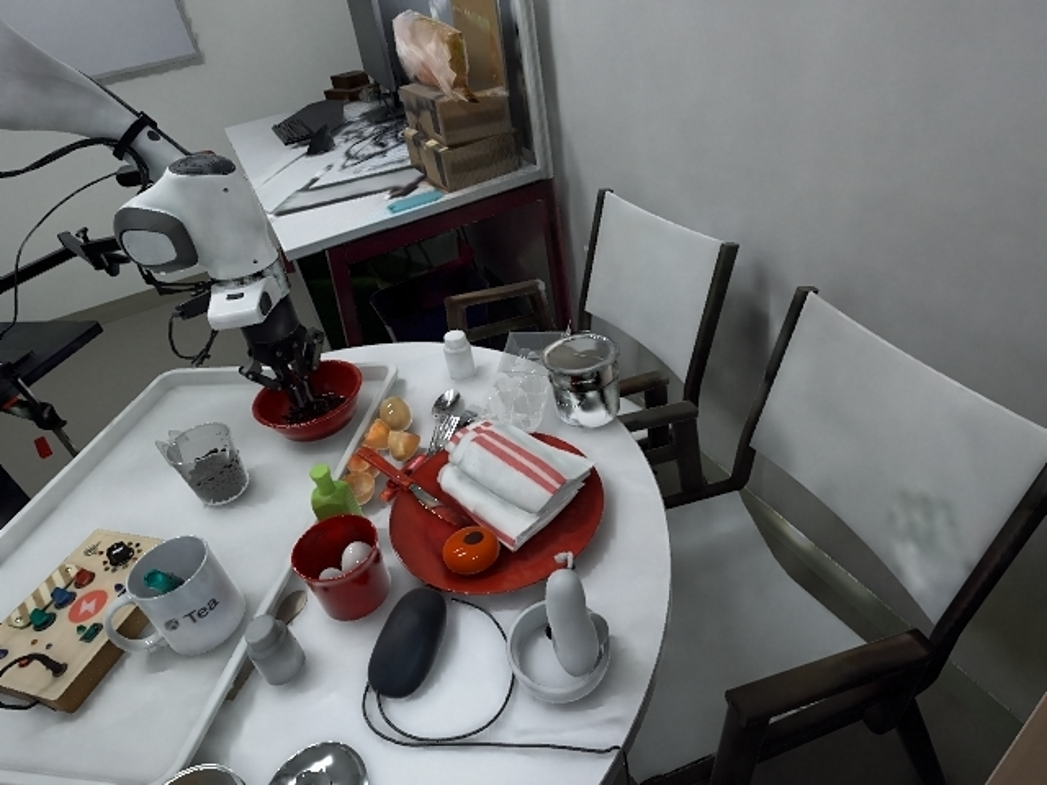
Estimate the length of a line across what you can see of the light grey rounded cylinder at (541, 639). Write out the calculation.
Actual size: about 9.2 cm
Edge pixels: (507, 657), (595, 613)
Size in pixels = sqrt((595 - 507)^2 + (657 - 613)^2) = 98 px
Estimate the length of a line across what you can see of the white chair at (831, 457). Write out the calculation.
Actual size: about 58.0 cm
Edge pixels: (831, 306), (831, 732)
Size in pixels = 732 - 306 = 426 px
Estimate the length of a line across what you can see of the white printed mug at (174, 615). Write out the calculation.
Actual size: about 11.6 cm
Edge pixels: (137, 560), (200, 652)
Size in pixels = sqrt((200 - 137)^2 + (652 - 560)^2) = 112 px
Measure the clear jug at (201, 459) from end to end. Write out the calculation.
Actual size: about 11.2 cm
Edge pixels: (189, 428), (219, 505)
Size in pixels = sqrt((219 - 189)^2 + (505 - 428)^2) = 83 px
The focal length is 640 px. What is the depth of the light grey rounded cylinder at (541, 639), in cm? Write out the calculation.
Distance = focal length * actual size / size in pixels = 640 * 9.2 / 98 = 60.1 cm
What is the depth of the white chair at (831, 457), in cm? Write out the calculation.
Distance = focal length * actual size / size in pixels = 640 * 58.0 / 426 = 87.1 cm
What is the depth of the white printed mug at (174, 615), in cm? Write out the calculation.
Distance = focal length * actual size / size in pixels = 640 * 11.6 / 112 = 66.3 cm
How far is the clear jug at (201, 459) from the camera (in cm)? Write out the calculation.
Distance = focal length * actual size / size in pixels = 640 * 11.2 / 83 = 86.4 cm
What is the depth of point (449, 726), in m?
0.577
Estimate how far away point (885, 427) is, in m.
0.893
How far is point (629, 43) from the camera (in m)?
1.356
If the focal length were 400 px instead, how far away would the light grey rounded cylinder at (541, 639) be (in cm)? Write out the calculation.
Distance = focal length * actual size / size in pixels = 400 * 9.2 / 98 = 37.6 cm
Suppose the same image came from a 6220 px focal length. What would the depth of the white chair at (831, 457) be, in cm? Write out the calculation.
Distance = focal length * actual size / size in pixels = 6220 * 58.0 / 426 = 846.9 cm
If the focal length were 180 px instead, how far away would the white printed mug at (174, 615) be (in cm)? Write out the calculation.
Distance = focal length * actual size / size in pixels = 180 * 11.6 / 112 = 18.6 cm
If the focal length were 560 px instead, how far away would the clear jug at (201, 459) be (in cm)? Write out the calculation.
Distance = focal length * actual size / size in pixels = 560 * 11.2 / 83 = 75.6 cm
